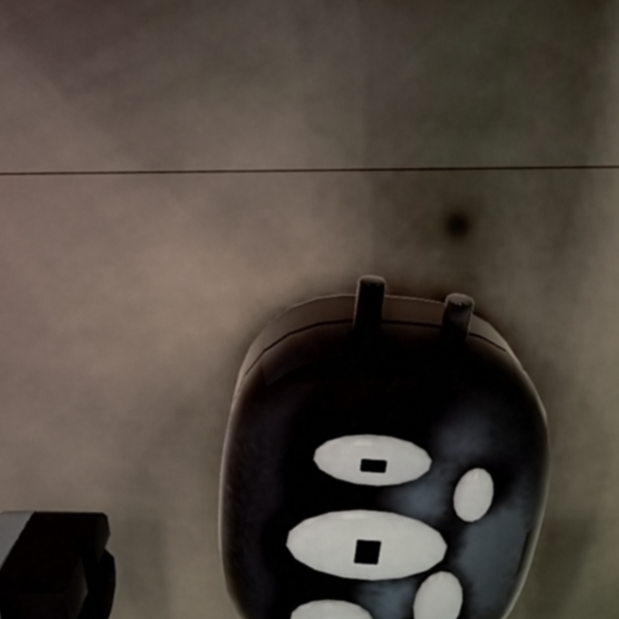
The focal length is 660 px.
The distance from the camera to the black rounded gadget at x=446, y=460 is 3.9 inches.
The distance from the camera to the point at x=552, y=471 is 5.3 inches.
The distance from the camera to the point at x=109, y=83 is 4.1 inches.
The distance from the camera to the point at x=95, y=13 is 4.0 inches.
The distance from the camera to the point at x=289, y=556 is 4.1 inches.
The distance from the camera to the point at x=157, y=74 is 4.1 inches.
